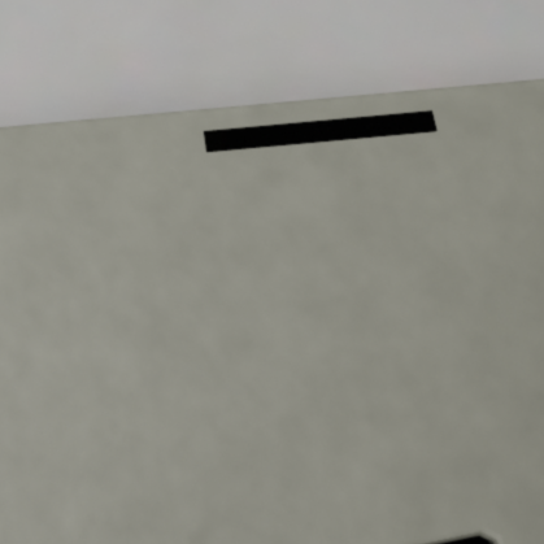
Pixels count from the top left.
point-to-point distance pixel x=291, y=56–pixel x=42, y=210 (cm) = 5.8
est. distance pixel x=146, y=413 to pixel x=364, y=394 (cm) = 1.5
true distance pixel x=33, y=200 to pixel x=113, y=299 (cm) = 1.0
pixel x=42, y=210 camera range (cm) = 7.7
